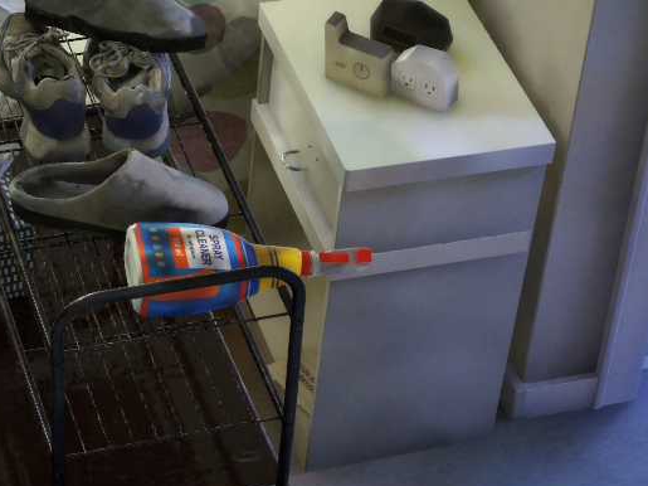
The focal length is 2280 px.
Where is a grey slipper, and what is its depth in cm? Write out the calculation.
Location: (96, 186)
Opposite edges: (15, 212), (208, 183)
Size in the image = sqrt((208 - 15)^2 + (212 - 183)^2) = 195 px
Real size ≈ 23.5 cm
Depth = focal length * real size / size in the image = 2280 * 23.5 / 195 = 274.8 cm
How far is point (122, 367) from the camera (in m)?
3.03
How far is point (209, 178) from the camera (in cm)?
405.7
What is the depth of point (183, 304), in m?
2.61
